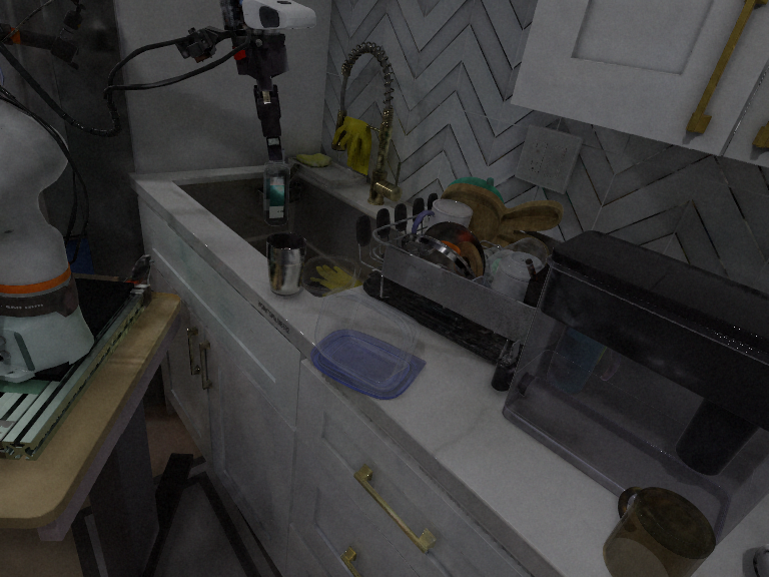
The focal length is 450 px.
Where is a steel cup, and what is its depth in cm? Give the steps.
Location: (291, 262)
Edge pixels: (286, 232), (286, 296)
Size in pixels = 296 - 232 = 64 px
Physical size: about 11.6 cm
Depth = focal length * physical size / size in pixels = 450 * 11.6 / 64 = 81.6 cm
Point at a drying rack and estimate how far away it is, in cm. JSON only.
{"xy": [483, 312], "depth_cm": 69.0}
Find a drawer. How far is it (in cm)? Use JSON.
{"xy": [368, 551], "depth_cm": 77.0}
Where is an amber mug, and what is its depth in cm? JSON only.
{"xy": [646, 542], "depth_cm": 41.2}
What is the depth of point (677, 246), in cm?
86.0
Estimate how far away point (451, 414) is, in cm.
61.5
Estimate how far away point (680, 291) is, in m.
0.449
